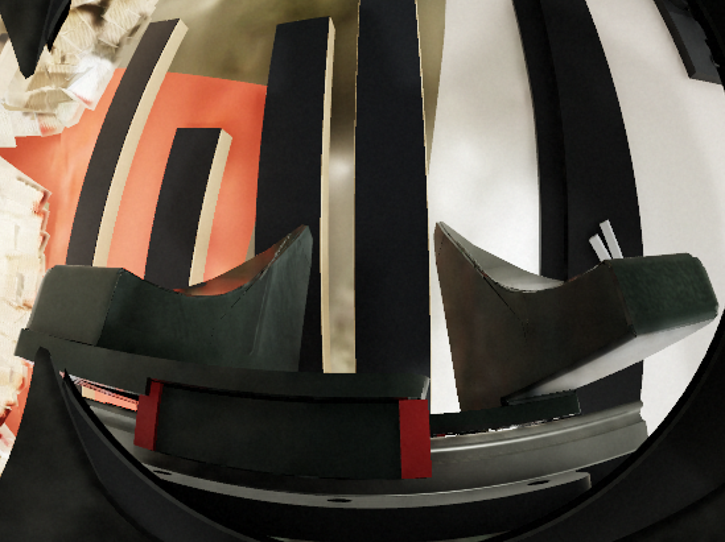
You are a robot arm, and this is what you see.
Work out how far left or right the black wooden slat at [396, 77] is from the claw. [centimeters]

I need to move sideways to line up with the black wooden slat at [396, 77], and the move is 1.5 cm to the right.

Work out how far left or right the surface at [271, 189] is from the claw. [centimeters]

Compared with the fingertips, the surface at [271, 189] sits off to the side by 5.8 cm to the left.

How much left-right adjustment before the fingers are lined up with the surface at [412, 12], in centimeters?

In the left-right direction, the surface at [412, 12] is displaced from the claw by 2.7 cm to the right.

camera to the black wooden slat at [396, 77] distance pls
[centimeters]

The camera sees the black wooden slat at [396, 77] at a depth of 20.0 cm.

